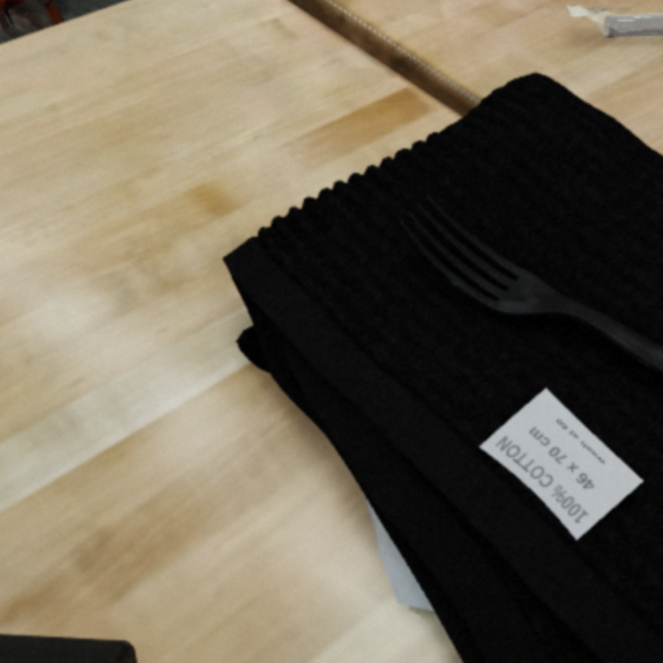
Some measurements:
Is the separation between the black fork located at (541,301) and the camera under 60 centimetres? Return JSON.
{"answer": true}
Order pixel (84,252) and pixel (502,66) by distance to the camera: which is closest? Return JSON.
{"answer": "pixel (84,252)"}
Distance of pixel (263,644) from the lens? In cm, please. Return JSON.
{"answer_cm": 23.3}
